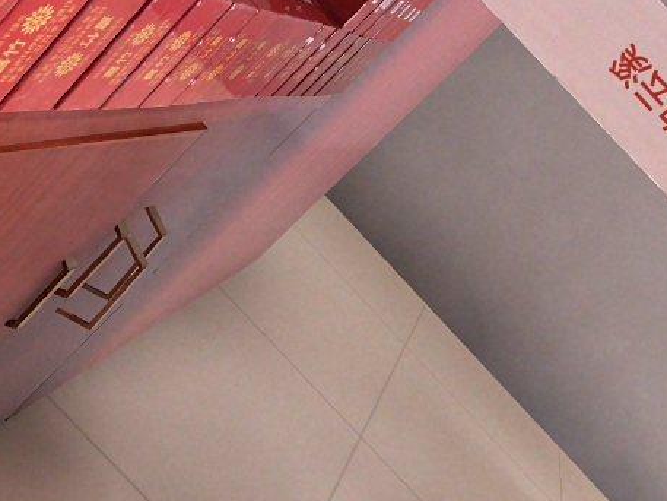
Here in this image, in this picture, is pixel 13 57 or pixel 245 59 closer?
pixel 13 57

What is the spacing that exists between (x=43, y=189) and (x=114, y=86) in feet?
0.339

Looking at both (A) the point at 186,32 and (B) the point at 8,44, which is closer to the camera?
(B) the point at 8,44

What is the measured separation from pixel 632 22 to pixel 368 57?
46.4cm

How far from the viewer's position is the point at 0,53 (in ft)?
1.235

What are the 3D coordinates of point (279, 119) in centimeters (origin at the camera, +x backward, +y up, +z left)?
(-100.8, 15.1, 6.1)

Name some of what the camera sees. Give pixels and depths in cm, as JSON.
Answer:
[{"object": "white carton", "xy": [549, 6], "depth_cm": 62.7}]

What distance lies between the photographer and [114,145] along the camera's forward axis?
1.967ft

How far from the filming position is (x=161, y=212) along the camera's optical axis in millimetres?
938

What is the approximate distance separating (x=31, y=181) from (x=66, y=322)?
53.7cm

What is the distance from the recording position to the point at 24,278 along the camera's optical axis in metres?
0.703

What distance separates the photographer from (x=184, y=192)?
0.942m

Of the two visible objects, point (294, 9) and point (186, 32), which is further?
point (294, 9)

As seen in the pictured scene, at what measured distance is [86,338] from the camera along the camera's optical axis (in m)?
1.269

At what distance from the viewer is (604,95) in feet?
2.118

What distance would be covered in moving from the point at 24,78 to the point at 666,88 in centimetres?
45.6

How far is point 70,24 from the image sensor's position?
40.3 cm

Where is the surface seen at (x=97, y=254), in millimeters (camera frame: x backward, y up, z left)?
(-872, -5, 232)
